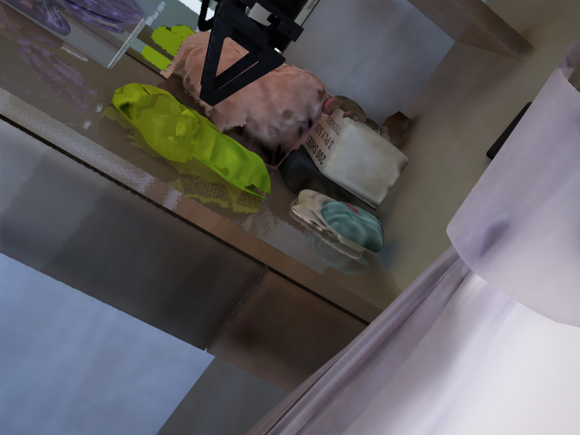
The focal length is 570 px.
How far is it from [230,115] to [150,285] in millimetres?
283

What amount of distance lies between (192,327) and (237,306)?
4.5cm

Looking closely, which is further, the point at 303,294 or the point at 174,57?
the point at 174,57

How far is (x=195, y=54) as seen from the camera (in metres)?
0.722

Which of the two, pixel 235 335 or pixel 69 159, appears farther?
pixel 235 335

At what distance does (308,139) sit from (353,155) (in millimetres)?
119

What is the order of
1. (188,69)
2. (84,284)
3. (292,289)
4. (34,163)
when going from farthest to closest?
(188,69) → (292,289) → (84,284) → (34,163)

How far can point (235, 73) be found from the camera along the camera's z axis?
1.859 ft

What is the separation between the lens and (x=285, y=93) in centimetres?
72.9

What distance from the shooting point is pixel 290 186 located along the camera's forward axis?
719 millimetres

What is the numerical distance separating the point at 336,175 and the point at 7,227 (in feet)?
1.334

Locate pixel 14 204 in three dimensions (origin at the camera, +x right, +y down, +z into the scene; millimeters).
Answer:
(-219, -10, 455)

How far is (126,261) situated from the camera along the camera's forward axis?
0.488 meters

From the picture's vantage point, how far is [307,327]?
542 mm

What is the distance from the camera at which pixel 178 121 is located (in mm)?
489

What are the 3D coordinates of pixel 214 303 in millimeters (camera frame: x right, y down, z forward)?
(-68, 78, 517)

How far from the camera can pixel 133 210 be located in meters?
0.471
